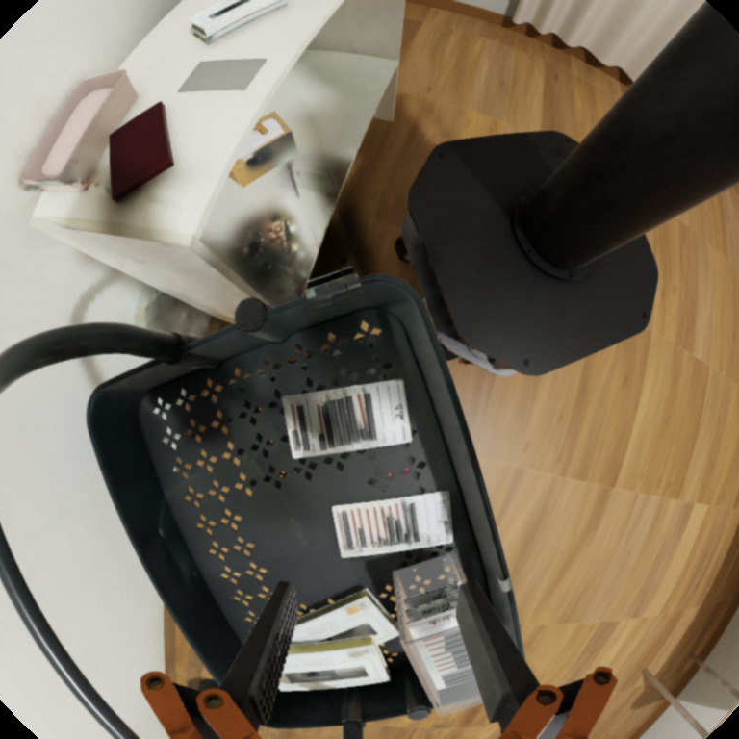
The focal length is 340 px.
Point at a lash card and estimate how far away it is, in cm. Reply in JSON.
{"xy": [364, 536], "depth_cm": 26.7}
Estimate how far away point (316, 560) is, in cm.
26.8
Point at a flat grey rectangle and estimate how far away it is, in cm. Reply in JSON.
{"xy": [211, 70], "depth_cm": 24.6}
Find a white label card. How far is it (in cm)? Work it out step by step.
Position in the image: (341, 427)
Opposite edges: (287, 428), (407, 410)
Size in the image = √((407 - 287)² + (428 - 410)²) = 121 px
Physical size ≈ 9.8 cm
Depth = focal length · physical size / size in the image = 340 · 9.8 / 121 = 27.5 cm
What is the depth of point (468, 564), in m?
0.268
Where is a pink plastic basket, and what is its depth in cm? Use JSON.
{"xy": [90, 106], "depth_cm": 21.5}
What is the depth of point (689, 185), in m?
0.204
